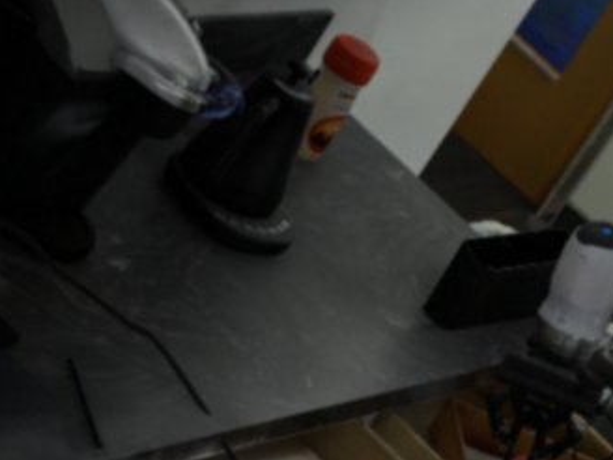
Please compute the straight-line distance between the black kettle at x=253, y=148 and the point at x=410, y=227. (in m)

0.42

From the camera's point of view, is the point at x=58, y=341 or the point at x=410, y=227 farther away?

point at x=410, y=227

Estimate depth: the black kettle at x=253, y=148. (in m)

3.96

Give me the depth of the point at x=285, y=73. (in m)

3.99

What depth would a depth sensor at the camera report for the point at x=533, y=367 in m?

3.86

